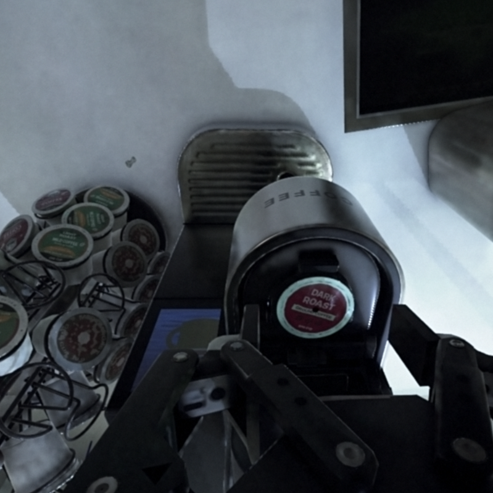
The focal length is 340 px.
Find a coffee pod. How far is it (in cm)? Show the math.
Location: (128, 273)
Edges: (110, 249), (144, 278)
Apparent size = sqrt((144 - 110)**2 + (278 - 249)**2) = 45 px
Actual size ~ 4.9 cm
Depth = focal length * actual size / apparent size = 340 * 4.9 / 45 = 37.0 cm
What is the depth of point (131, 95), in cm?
40.4
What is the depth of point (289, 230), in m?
0.19
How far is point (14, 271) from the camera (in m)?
0.30
